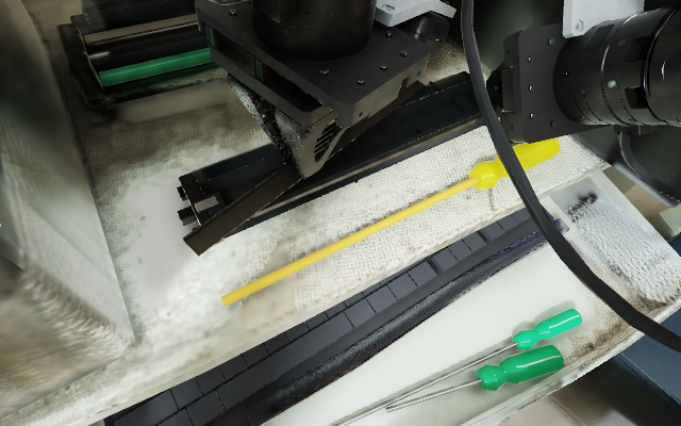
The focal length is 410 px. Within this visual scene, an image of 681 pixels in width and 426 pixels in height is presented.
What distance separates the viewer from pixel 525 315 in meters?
0.393

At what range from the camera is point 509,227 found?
416 mm

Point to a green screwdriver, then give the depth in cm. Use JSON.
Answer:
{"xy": [540, 356], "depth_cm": 35.2}

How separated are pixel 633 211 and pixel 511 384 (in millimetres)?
207

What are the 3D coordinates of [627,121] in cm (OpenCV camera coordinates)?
(15.4, -4.9, 21.8)

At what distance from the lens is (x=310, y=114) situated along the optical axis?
0.186 m

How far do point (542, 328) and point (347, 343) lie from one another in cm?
18.0

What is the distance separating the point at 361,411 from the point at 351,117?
263 mm

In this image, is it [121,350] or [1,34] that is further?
[1,34]

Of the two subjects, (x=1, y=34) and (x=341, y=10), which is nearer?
(x=341, y=10)

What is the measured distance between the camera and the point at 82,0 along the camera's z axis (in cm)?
33.2

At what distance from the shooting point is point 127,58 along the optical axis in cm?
33.4

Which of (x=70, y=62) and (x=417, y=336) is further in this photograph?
(x=417, y=336)

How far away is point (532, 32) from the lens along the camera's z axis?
0.230 metres

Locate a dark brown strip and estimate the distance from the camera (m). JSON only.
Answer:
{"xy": [260, 192], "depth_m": 0.259}

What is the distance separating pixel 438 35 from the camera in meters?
0.240

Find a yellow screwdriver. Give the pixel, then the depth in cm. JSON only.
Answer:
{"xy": [483, 178], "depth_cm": 30.9}

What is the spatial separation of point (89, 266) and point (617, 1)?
325 millimetres

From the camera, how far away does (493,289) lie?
0.404 meters

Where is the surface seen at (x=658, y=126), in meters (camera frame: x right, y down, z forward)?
(0.178, -0.049, 0.228)
